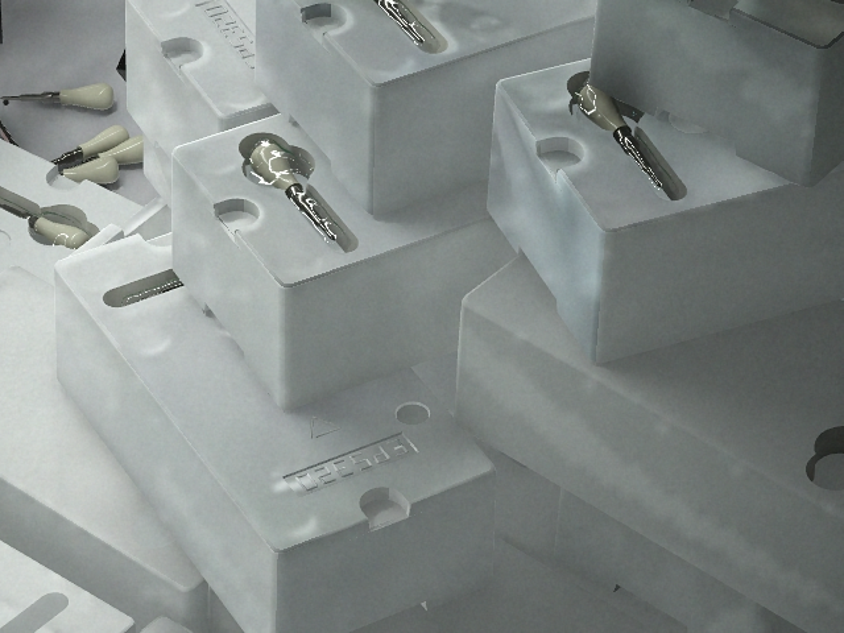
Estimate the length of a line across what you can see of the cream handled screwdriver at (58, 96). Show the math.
True span ~ 8.7 cm
Endpoints: (20, 96), (114, 96)
Apparent span = 114 - 20 = 94 px
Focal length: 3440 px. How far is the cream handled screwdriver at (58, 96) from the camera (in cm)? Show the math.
Depth = focal length * true span / apparent span = 3440 * 8.7 / 94 = 318.4 cm
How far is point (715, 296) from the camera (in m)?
2.16
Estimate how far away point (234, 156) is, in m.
2.31
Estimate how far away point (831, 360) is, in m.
2.16
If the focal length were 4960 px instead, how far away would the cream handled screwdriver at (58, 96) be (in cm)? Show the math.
Depth = focal length * true span / apparent span = 4960 * 8.7 / 94 = 459.1 cm
